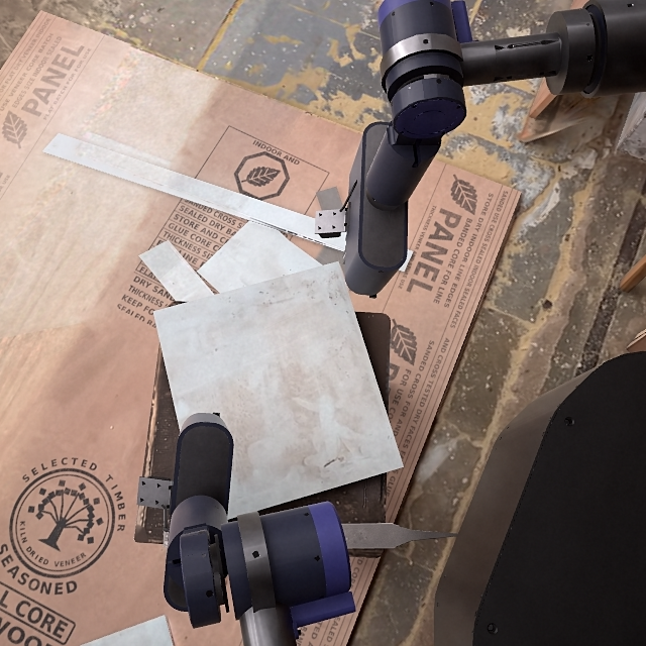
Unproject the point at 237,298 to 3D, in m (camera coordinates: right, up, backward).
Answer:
(-0.108, 0.031, -0.814)

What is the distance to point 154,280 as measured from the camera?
1342 millimetres

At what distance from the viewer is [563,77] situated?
49.3 cm

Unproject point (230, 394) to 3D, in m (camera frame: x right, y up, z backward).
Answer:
(-0.112, -0.086, -0.780)

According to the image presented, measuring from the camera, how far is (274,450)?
76.1 centimetres

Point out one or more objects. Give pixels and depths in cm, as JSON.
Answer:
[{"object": "long white strip", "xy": [140, 169], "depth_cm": 141.0}, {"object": "short white strip", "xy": [157, 261], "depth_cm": 135.0}, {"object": "grey steel flat file", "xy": [400, 537], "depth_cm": 74.4}]

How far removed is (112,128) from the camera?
4.729 feet

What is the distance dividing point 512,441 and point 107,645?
0.79m

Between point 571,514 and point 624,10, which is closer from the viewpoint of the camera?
point 624,10

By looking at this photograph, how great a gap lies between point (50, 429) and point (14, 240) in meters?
0.42

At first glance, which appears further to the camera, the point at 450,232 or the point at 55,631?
the point at 450,232

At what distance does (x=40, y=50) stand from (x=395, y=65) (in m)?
1.31

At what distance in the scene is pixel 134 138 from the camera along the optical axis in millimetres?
1434

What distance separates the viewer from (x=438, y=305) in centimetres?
132.4

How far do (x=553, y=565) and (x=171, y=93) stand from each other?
1.23m

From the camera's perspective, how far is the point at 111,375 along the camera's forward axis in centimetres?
128.6

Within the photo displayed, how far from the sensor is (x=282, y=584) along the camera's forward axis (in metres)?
0.40

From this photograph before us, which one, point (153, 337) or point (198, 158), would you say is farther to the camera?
point (198, 158)
